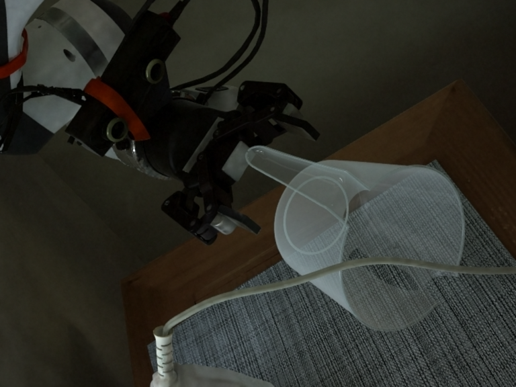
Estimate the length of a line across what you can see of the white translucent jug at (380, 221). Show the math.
Real span ≈ 15.7 cm
Edge pixels: (276, 209), (464, 232)
Apparent span = √((464 − 276)² + (232 − 209)²) = 189 px
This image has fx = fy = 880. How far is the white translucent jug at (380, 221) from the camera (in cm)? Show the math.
Depth = focal length × real span / apparent span = 880 × 15.7 / 189 = 73.1 cm
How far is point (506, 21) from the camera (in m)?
1.19
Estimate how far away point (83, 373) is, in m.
0.94
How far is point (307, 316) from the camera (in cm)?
78.7
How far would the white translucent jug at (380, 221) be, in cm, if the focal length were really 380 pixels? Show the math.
Depth = focal length × real span / apparent span = 380 × 15.7 / 189 = 31.6 cm
